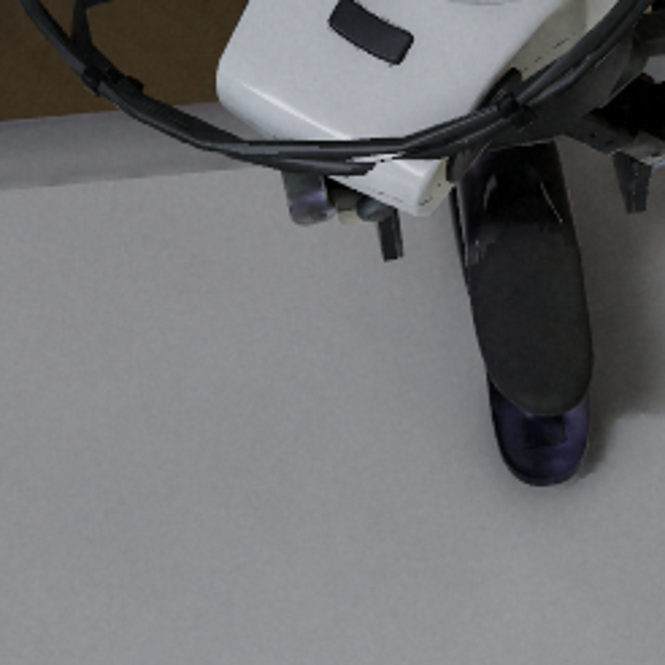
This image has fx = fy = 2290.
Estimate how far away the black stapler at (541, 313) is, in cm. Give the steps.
True size: about 3.8 cm
Edges: (476, 327), (586, 305)
Apparent size = sqrt((586 - 476)^2 + (327 - 305)^2) = 112 px
Distance from the camera = focal length * true size / apparent size = 2290 * 3.8 / 112 = 77.7 cm
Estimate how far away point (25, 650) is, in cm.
79.8
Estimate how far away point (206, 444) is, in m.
0.82
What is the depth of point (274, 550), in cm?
80.9
